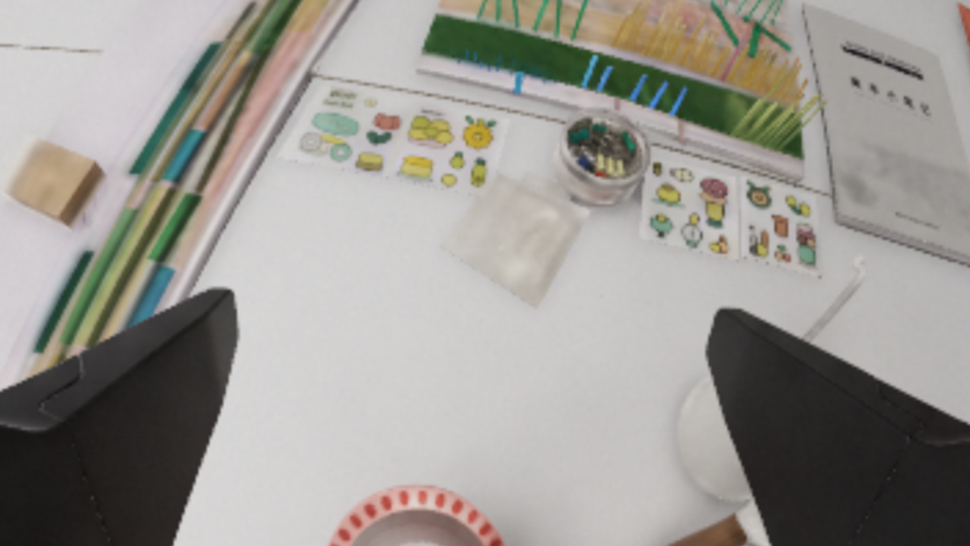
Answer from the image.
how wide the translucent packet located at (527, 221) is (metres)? 0.068 m.
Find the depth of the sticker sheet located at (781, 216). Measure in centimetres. 41.9 cm.
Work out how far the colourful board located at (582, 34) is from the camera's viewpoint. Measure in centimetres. 46.2 cm.
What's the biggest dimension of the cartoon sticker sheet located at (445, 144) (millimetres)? 142 mm.
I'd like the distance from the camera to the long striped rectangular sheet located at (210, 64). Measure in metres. 0.440 m.
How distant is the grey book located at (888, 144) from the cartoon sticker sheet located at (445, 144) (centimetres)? 37.9 cm.
